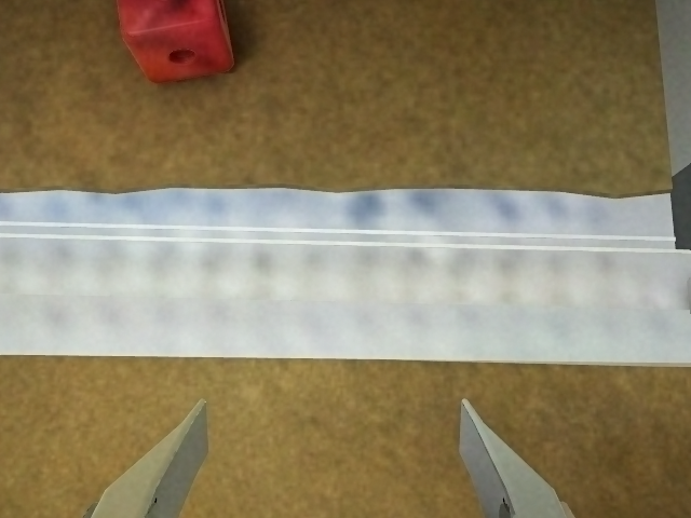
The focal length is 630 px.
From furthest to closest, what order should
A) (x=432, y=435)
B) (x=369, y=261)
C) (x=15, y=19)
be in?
(x=432, y=435) > (x=15, y=19) > (x=369, y=261)

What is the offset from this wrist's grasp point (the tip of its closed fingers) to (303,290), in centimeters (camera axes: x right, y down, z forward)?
(-1.1, -4.1, 2.8)

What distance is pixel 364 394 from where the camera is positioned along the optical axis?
1.500 feet

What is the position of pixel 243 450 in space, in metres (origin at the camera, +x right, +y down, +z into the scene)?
(-0.073, 0.136, 0.451)

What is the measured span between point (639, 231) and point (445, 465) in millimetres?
267

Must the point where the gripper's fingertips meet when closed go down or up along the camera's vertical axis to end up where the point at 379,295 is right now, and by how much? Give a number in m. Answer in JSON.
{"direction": "up", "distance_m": 0.039}

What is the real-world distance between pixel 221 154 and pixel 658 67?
0.561 ft

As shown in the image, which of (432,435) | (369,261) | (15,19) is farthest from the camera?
(432,435)

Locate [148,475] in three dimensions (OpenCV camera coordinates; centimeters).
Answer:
(-4.8, 5.2, 15.3)

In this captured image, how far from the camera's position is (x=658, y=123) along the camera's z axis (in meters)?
0.240

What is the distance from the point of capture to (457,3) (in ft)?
0.825

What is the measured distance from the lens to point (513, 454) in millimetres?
163

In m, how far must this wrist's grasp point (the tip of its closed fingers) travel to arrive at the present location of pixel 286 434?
0.266

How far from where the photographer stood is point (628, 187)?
0.769 feet

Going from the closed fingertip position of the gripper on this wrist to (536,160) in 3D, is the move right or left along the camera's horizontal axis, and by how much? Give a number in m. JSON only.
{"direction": "right", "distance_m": 0.075}

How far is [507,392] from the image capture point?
0.455 metres

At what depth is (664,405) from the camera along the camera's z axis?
45.1 cm

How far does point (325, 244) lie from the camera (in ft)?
0.758

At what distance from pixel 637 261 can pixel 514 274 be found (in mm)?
45

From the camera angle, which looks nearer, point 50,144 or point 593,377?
point 50,144

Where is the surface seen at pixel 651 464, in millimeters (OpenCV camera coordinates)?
(214, 144, 443)

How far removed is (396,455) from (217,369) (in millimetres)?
143

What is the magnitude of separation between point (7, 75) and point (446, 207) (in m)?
0.177

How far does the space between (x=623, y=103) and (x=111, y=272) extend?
202 millimetres

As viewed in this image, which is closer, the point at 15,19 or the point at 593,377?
the point at 15,19

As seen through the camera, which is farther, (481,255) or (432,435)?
(432,435)

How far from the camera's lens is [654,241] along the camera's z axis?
0.232 m
